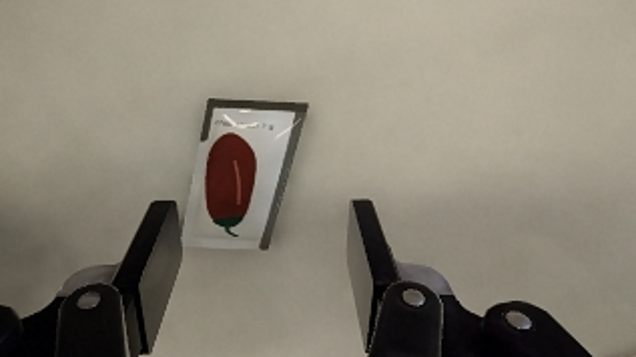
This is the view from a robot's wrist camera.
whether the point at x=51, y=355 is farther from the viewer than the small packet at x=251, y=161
no
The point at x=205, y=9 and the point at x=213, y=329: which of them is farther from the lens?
The point at x=213, y=329 is deeper.
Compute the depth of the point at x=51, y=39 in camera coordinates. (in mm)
Around 145 millimeters.
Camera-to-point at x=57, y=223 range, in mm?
178 millimeters, roughly.
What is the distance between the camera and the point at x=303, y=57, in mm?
Estimated at 157 millimeters.
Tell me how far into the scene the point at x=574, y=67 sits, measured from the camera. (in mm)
About 168 millimeters.
